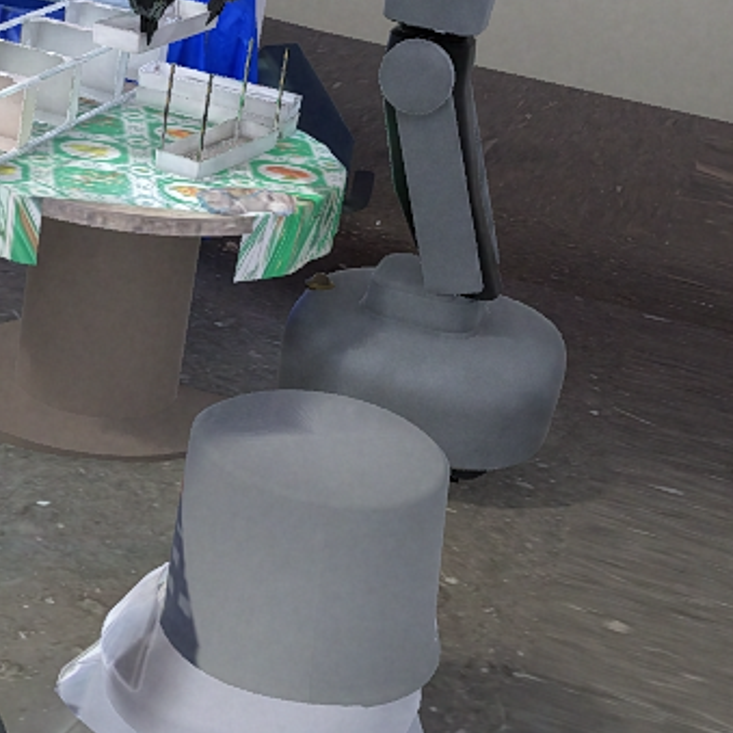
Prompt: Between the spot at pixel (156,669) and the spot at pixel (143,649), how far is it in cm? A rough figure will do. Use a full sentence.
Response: The spot at pixel (143,649) and the spot at pixel (156,669) are 4 centimeters apart.

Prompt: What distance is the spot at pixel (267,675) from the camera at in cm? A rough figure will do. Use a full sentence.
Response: The spot at pixel (267,675) appears at a camera distance of 259 centimeters.

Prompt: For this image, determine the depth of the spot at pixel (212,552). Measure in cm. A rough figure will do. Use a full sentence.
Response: From where the picture was taken, the spot at pixel (212,552) is about 258 centimeters away.

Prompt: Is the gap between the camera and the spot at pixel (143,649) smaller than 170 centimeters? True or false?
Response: False.

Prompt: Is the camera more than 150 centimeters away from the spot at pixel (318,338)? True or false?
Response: True.

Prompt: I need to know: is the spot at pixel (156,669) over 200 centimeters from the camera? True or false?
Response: True.

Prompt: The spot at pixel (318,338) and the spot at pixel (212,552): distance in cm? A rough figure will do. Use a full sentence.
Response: In the real scene, the spot at pixel (318,338) and the spot at pixel (212,552) are separated by 117 centimeters, point to point.

